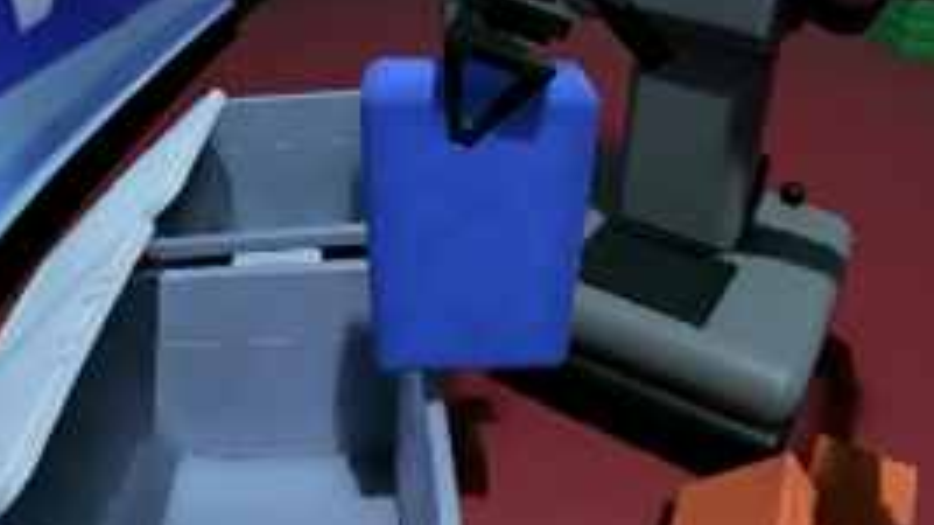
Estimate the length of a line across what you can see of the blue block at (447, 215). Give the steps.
Physical size ≈ 14.7 cm
Endpoints: (364, 215), (587, 215)
Apparent size = 587 - 364 = 223 px
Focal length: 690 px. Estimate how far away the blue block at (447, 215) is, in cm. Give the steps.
Depth = focal length * physical size / apparent size = 690 * 14.7 / 223 = 45.5 cm
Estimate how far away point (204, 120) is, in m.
0.890
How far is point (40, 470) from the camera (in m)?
0.495
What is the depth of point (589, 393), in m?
0.849
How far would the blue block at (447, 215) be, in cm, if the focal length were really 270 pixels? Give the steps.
Depth = focal length * physical size / apparent size = 270 * 14.7 / 223 = 17.8 cm
